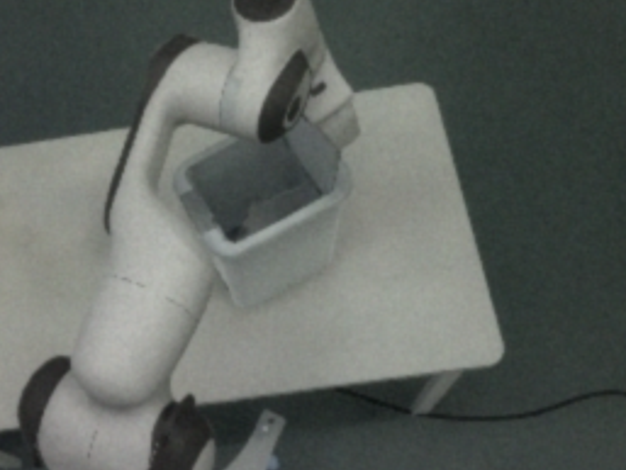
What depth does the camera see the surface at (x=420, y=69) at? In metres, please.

2.65 meters

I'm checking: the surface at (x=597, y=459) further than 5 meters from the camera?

No

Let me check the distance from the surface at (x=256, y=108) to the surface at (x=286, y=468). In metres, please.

1.52 meters

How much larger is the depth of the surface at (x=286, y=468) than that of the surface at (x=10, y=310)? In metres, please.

0.63 meters

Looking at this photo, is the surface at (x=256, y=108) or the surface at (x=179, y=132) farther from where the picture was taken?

The surface at (x=179, y=132)

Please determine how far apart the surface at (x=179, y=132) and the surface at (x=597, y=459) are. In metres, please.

1.36 meters

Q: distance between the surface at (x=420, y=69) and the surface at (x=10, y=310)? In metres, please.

1.59 meters

